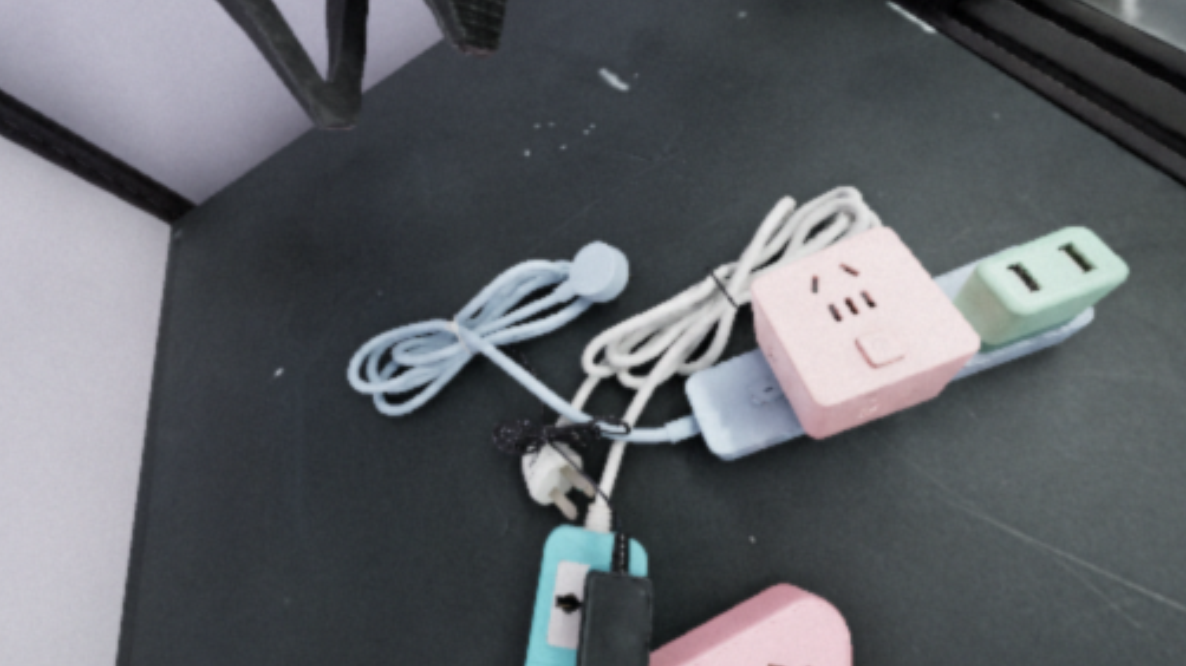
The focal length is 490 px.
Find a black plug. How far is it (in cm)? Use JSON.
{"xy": [610, 619], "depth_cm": 18.1}
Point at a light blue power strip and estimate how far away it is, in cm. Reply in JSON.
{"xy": [757, 400], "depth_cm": 24.3}
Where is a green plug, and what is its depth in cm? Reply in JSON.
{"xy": [1066, 258], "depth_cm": 18.2}
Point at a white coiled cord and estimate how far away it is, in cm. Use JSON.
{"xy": [648, 386], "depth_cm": 27.6}
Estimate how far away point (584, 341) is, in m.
0.328
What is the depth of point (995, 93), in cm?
29.5
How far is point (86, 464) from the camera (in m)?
0.434
